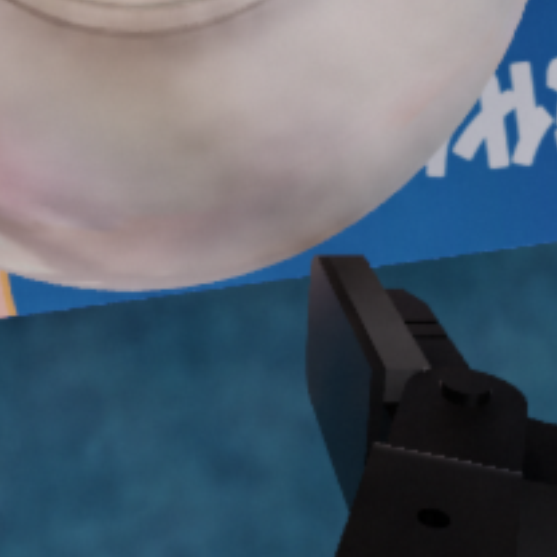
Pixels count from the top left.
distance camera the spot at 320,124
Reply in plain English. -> The spot at 320,124 has a depth from the camera of 11.3 cm.
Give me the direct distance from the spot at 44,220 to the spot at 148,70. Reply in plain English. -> Measured point to point, the spot at 44,220 and the spot at 148,70 are 2.3 cm apart.
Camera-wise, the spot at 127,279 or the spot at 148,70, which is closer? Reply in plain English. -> Of the spot at 127,279 and the spot at 148,70, the shallower in depth is the spot at 148,70.
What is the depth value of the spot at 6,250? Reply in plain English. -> The distance from the camera to the spot at 6,250 comes out to 12.7 cm.
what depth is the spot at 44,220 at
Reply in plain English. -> Seen from the camera, the spot at 44,220 lies at a depth of 11.7 cm.
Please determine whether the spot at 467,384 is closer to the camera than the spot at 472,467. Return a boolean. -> false
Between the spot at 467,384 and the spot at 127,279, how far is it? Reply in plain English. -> The spot at 127,279 and the spot at 467,384 are 4.5 cm apart.
